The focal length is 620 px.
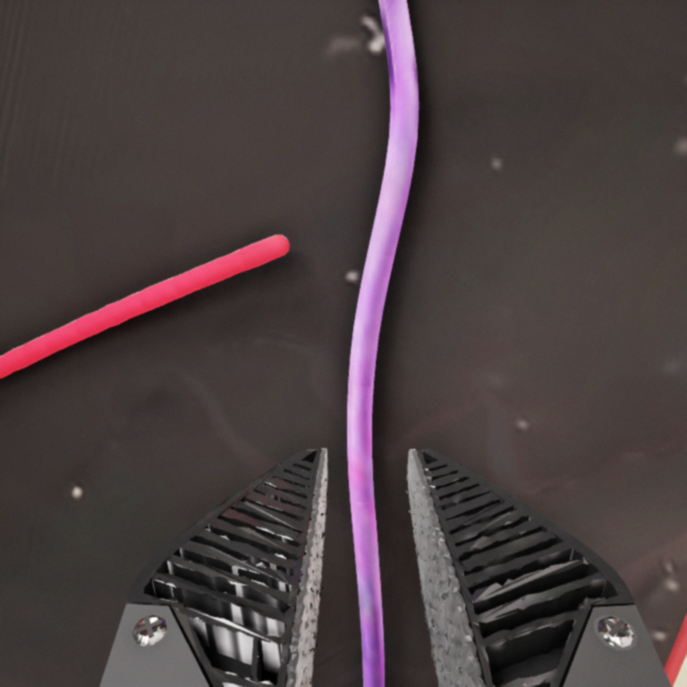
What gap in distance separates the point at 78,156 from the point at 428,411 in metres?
0.107

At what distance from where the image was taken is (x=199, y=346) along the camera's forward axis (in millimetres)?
158

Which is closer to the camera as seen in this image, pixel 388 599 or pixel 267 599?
pixel 267 599

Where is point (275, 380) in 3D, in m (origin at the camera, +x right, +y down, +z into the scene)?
(-0.018, 0.010, 0.161)

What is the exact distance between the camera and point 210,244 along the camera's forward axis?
0.495 feet

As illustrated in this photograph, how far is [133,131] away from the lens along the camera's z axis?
14.4 cm

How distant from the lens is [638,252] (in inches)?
6.04

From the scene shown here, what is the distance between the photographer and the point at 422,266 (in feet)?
0.503

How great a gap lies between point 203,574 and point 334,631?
103mm

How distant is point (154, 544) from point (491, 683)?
0.394 feet

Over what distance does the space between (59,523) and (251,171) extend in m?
0.111

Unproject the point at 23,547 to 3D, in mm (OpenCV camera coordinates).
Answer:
(-90, 58, 175)

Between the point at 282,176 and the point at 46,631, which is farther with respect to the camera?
the point at 46,631

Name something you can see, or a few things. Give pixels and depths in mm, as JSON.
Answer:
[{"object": "purple pipe cleaner", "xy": [404, 72], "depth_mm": 134}, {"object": "red pipe cleaner", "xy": [232, 267], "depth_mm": 143}]

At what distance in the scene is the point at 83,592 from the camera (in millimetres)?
179

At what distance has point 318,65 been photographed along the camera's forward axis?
14.0 centimetres

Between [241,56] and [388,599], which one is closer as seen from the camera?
[241,56]

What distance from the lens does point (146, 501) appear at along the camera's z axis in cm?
17.1
